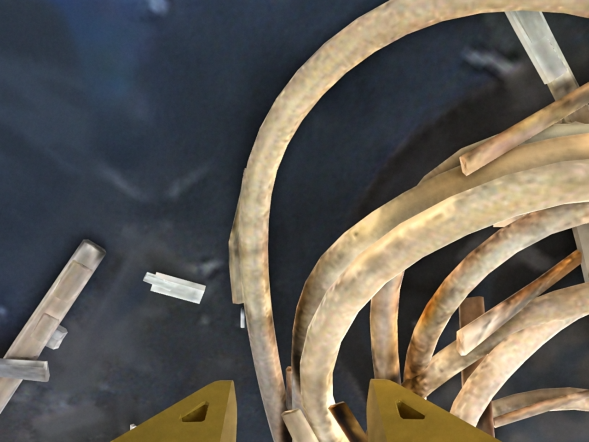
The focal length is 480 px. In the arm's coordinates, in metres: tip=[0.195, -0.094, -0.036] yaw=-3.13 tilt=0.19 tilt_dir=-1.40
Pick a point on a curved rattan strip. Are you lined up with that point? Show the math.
Curved rattan strip: pixel (566, 177)
Going straight down, the gripper lands at: (302, 367)
Gap right in the picture ≈ 0.049 m
Gap up in the picture ≈ 0.048 m
Picture right, in the arm's axes = (cos(yaw), sin(yaw)) = (cos(-3.13), sin(-3.13)) = (-1.000, -0.012)
Picture up, in the arm's axes = (-sin(yaw), cos(yaw)) = (0.012, -1.000)
Move = gap right × picture right + gap up × picture up = 0.049 × (-1.000, -0.012) + 0.048 × (0.012, -1.000) = (-0.048, -0.049) m
New position = tip + move = (0.195, -0.094) + (-0.048, -0.049) = (0.147, -0.143) m
Distance to move = √((-0.048)² + (-0.049)²) = 0.069 m
Lined up (within 0.02 m)? 0.069 ≥ 0.02, so no
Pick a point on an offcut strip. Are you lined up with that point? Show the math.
Offcut strip: pixel (34, 337)
Going straight down, the gripper lands at: (302, 367)
Gap right in the picture ≈ -0.096 m
Gap up in the picture ≈ -0.033 m (measured parallel to the ground, though from here the point appears above the landing spot)
Picture right, in the arm's axes = (cos(yaw), sin(yaw)) = (cos(-3.13), sin(-3.13)) = (-1.000, -0.012)
Picture up, in the arm's axes = (-sin(yaw), cos(yaw)) = (0.012, -1.000)
Move = gap right × picture right + gap up × picture up = -0.096 × (-1.000, -0.012) + (-0.033) × (0.012, -1.000) = (0.096, 0.034) m
New position = tip + move = (0.195, -0.094) + (0.096, 0.034) = (0.291, -0.060) m
Distance to move = √(0.096² + 0.034²) = 0.102 m
Lined up (within 0.02 m)? 0.102 ≥ 0.02, so no
